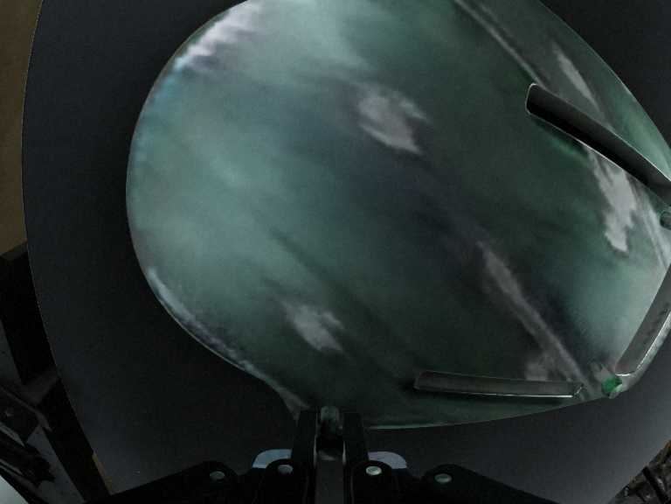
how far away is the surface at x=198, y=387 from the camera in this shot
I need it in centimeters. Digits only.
14.7
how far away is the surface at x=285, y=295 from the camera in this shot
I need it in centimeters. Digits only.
10.4
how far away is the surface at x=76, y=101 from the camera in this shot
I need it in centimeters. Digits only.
9.5
